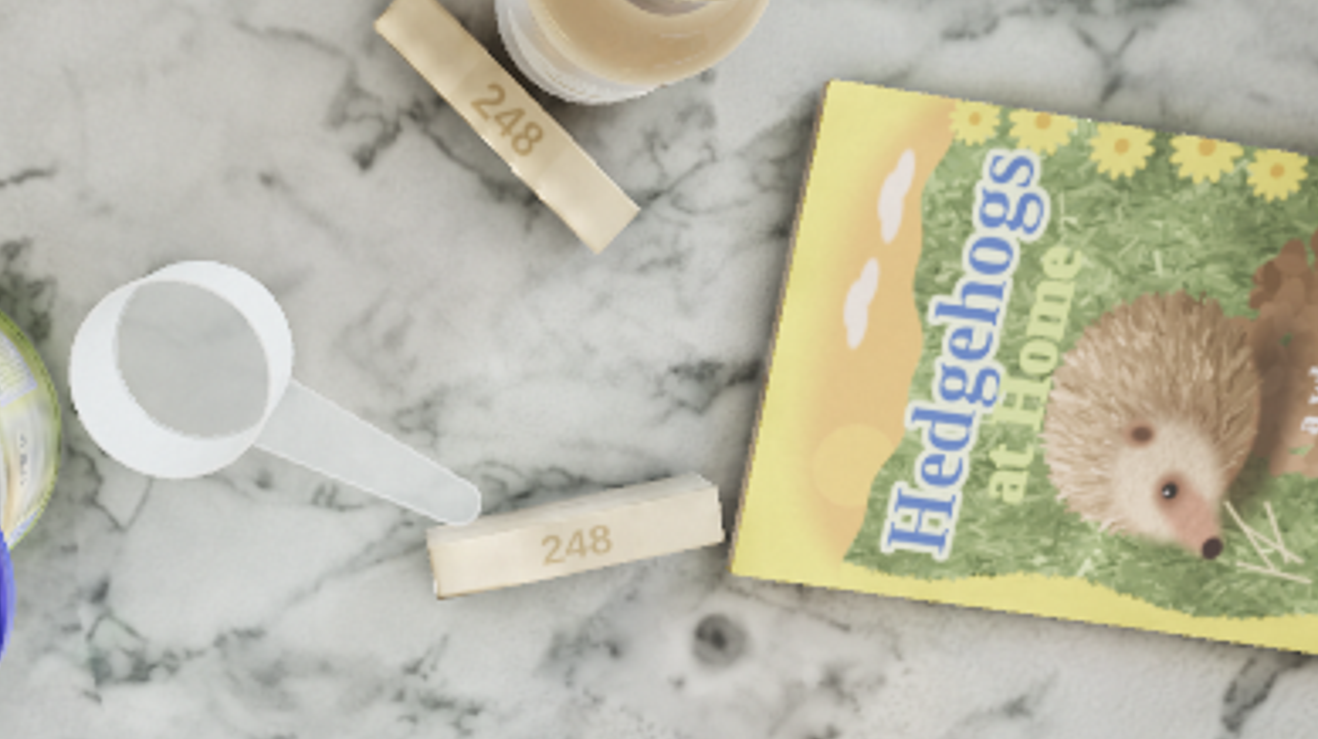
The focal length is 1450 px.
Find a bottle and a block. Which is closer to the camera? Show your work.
Bottle: pixel (581, 15), depth: about 26.6 cm
Block: pixel (564, 164), depth: about 34.7 cm
Comparison: 26.6 < 34.7
Closer to the camera: bottle
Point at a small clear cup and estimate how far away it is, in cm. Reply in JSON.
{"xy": [198, 408], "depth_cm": 38.3}
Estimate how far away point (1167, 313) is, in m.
0.38
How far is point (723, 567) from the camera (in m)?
0.40
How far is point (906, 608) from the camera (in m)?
0.41
